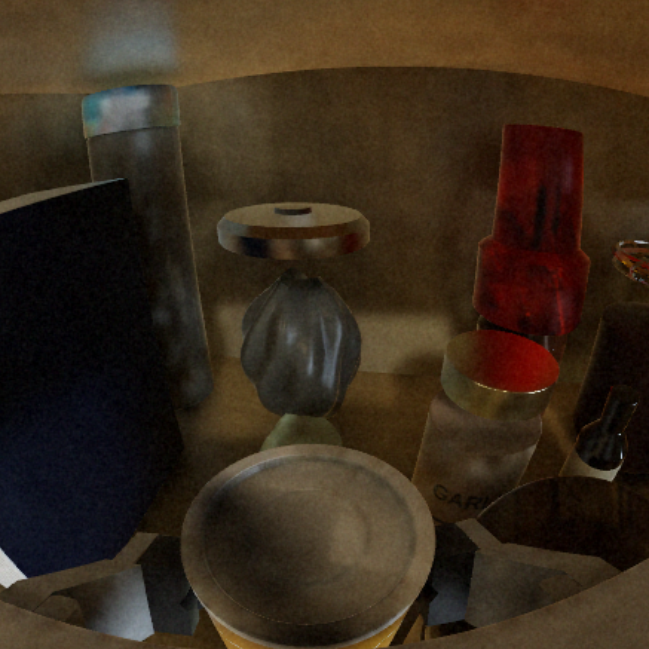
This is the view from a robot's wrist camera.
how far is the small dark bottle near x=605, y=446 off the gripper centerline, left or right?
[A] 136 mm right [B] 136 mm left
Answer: A
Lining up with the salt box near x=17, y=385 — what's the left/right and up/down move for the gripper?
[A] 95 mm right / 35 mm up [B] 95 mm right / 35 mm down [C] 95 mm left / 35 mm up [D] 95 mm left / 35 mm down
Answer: C
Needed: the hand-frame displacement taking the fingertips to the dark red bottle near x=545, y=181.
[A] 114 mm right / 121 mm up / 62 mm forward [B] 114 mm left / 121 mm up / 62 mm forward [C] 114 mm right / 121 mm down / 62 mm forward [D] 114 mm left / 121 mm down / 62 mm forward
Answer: A
